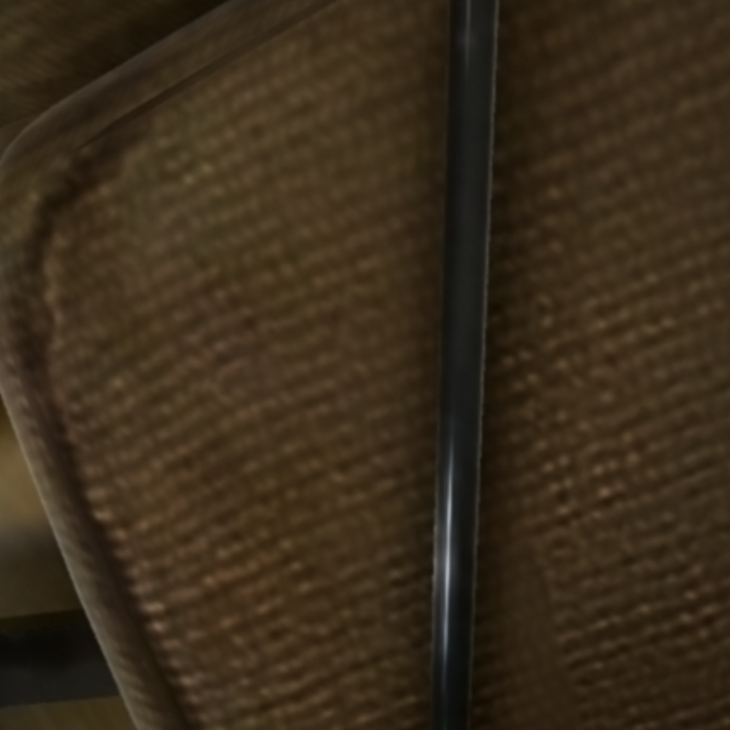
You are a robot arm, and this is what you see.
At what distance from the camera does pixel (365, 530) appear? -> Approximately 0.095 m
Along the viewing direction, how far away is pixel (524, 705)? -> Approximately 0.098 m
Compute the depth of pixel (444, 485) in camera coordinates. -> Approximately 0.086 m
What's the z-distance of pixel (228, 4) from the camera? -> Approximately 0.110 m
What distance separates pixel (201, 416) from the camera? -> Approximately 0.097 m
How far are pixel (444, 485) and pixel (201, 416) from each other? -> Approximately 0.039 m
